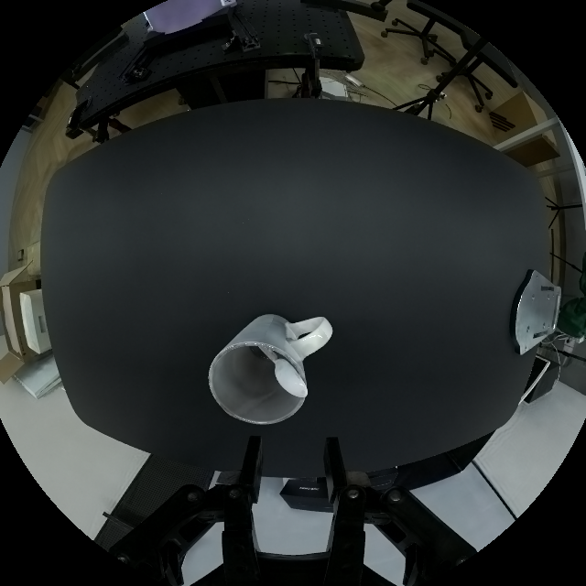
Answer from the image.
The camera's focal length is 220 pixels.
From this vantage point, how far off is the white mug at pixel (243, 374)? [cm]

about 23.7 cm

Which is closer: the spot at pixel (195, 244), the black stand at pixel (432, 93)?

the spot at pixel (195, 244)

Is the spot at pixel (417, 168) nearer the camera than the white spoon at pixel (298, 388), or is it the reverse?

the white spoon at pixel (298, 388)

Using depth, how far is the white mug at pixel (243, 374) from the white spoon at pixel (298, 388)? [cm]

about 9.7 cm

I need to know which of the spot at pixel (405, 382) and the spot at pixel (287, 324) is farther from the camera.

the spot at pixel (405, 382)

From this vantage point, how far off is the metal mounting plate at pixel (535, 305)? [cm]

about 27.0 cm

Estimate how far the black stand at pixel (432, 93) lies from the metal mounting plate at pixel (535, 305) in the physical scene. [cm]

about 74.4 cm

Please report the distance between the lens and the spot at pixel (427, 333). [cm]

about 29.6 cm

